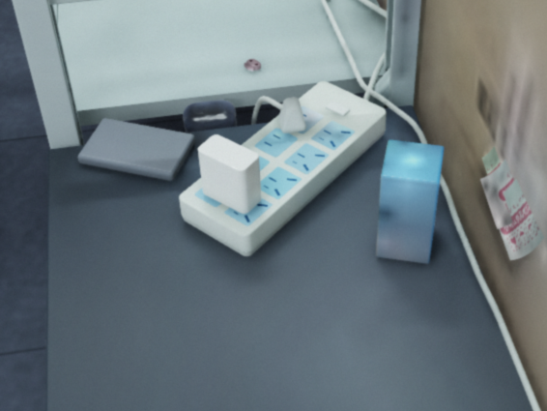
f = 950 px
Between the white power strip at (306, 155) and the light-blue box at (406, 170), the one that lies farther from the camera is the white power strip.
From where the picture was taken, pixel (359, 402) is about 79.1 centimetres away.
The picture puts the grey power bank at (150, 143) at a depth of 101.8 centimetres.
The distance between the lens and the white cable at (526, 386) is 79.1 centimetres.
The charger at (239, 186) has a depth from the camera of 88.2 centimetres.
Pixel (175, 279) has a depth from the camera of 89.5 centimetres.
The white power strip at (306, 155) and the grey power bank at (150, 143) sit about 17.3 centimetres from each other.
